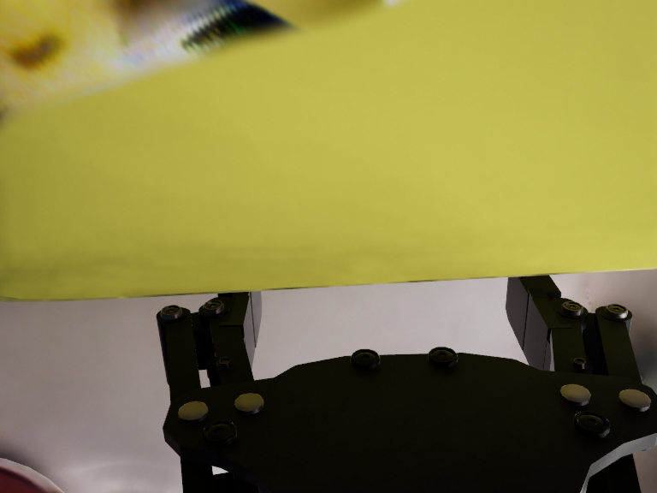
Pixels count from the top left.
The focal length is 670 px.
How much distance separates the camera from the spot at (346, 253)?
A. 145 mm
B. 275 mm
A
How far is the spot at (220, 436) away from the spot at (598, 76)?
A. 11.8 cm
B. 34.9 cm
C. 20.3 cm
A
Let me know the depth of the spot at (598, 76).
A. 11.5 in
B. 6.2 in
B
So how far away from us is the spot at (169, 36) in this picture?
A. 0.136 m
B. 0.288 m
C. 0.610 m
A
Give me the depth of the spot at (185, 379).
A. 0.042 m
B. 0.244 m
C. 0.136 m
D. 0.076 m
C
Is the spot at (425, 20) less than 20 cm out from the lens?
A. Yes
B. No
A
